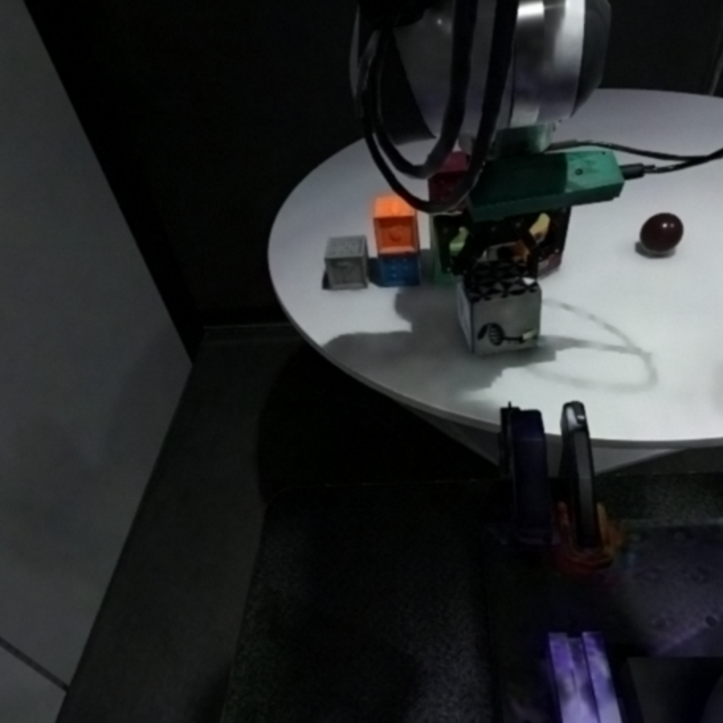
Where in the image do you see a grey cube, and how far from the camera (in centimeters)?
(340, 258), 79.4 centimeters

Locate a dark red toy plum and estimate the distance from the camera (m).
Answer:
(653, 232), 0.765 m

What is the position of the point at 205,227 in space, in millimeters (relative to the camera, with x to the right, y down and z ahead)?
(-454, -391, 1741)

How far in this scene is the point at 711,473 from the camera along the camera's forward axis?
14.69 inches

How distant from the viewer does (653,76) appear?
136.3 centimetres

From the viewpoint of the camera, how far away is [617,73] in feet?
4.484

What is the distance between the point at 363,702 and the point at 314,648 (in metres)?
0.042

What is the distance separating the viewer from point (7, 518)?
1.057m

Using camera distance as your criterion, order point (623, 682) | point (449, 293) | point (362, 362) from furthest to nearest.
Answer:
point (449, 293) → point (362, 362) → point (623, 682)

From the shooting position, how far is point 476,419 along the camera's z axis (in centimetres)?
61.6

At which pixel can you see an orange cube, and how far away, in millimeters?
(399, 233), 763 millimeters

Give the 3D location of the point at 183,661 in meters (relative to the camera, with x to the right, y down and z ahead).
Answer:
(-0.371, 0.627, 1.190)

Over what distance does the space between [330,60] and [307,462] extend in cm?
99.1

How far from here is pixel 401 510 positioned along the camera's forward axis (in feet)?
1.268

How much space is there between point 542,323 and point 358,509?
1.385ft

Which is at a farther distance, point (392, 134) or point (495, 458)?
point (495, 458)

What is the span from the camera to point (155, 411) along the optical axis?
1631mm

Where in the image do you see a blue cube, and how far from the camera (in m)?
(401, 274), 0.805 m

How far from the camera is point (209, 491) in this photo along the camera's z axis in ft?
4.963

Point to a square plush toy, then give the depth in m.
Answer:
(510,318), 0.656 m

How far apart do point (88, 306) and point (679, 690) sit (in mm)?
1383

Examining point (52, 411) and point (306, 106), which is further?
point (306, 106)
